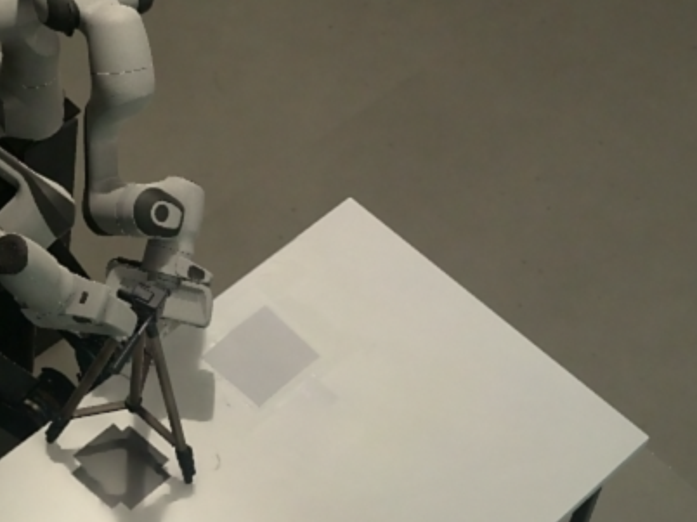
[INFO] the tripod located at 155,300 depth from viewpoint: 4.30 metres
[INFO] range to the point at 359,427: 4.69 metres
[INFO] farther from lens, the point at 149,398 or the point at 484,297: the point at 484,297
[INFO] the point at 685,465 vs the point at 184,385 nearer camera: the point at 184,385
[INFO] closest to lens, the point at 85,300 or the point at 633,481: the point at 85,300
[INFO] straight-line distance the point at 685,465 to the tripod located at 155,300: 1.77 metres
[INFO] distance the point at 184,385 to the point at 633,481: 1.33 metres
